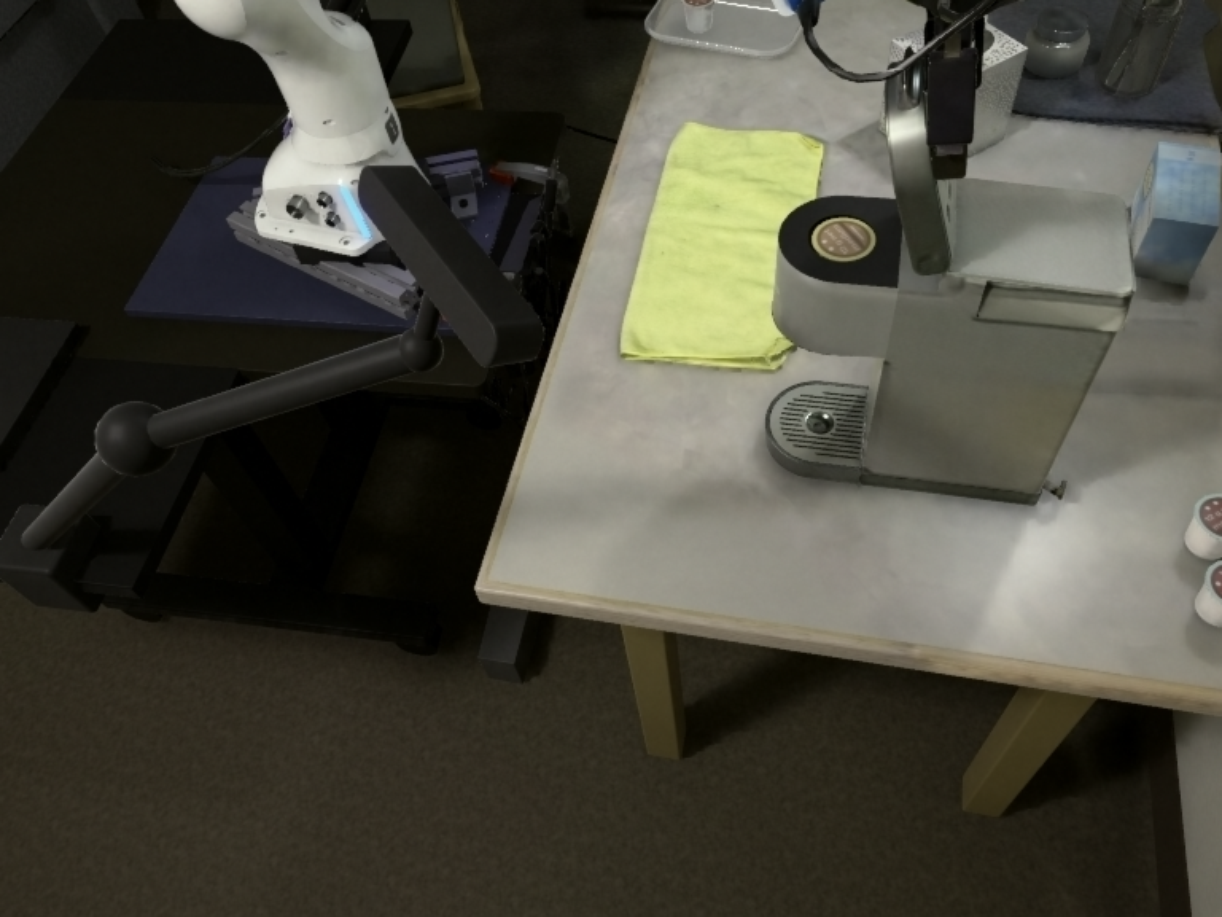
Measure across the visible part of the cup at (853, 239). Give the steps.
Real span ≈ 5.1 cm
Endpoints: (811, 239), (876, 239)
Span in pixels = 876 - 811 = 65 px
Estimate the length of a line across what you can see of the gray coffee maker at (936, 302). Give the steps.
Real span ≈ 28.6 cm
Endpoints: (799, 206), (1081, 404)
Span in pixels = √((1081 - 799)² + (404 - 206)²) = 345 px
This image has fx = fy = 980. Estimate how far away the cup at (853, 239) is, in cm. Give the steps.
Distance from the camera = focal length · real span / span in pixels = 980 · 5.1 / 65 = 76.9 cm
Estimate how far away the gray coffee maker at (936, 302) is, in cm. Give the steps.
Distance from the camera = focal length · real span / span in pixels = 980 · 28.6 / 345 = 81.2 cm
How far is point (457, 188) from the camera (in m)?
1.295
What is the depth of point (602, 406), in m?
1.072
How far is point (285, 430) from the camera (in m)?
2.082
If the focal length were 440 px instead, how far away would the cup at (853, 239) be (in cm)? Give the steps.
Distance from the camera = focal length · real span / span in pixels = 440 · 5.1 / 65 = 34.5 cm
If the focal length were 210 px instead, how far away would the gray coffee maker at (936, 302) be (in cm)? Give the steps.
Distance from the camera = focal length · real span / span in pixels = 210 · 28.6 / 345 = 17.4 cm
